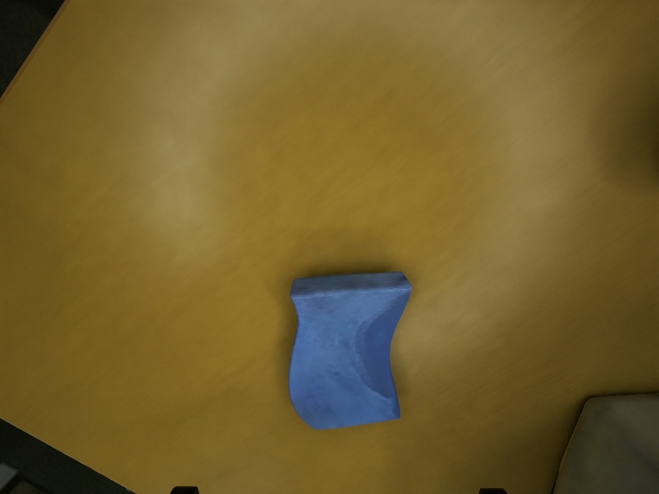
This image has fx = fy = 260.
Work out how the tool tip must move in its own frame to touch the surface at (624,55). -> 13.5 cm to the right, 14.7 cm up, 8.1 cm forward.
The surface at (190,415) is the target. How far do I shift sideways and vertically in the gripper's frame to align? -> 10.4 cm to the left, 7.6 cm down.
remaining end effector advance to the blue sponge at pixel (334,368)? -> 6.1 cm.
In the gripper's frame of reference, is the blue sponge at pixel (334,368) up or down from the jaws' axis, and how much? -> 1.8 cm down.
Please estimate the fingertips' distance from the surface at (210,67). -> 17.2 cm.
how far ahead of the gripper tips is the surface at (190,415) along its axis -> 7.6 cm.
